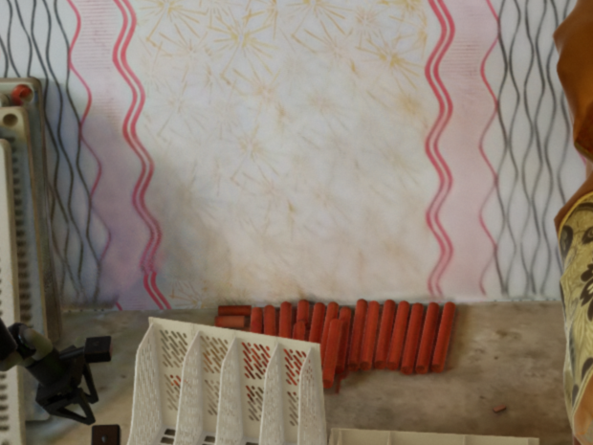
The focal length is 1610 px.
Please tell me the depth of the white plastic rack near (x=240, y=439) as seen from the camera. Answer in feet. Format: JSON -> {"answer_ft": 10.3}
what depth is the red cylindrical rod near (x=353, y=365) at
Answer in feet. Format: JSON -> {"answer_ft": 10.8}
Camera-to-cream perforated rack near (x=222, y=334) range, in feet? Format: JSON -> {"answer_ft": 9.9}
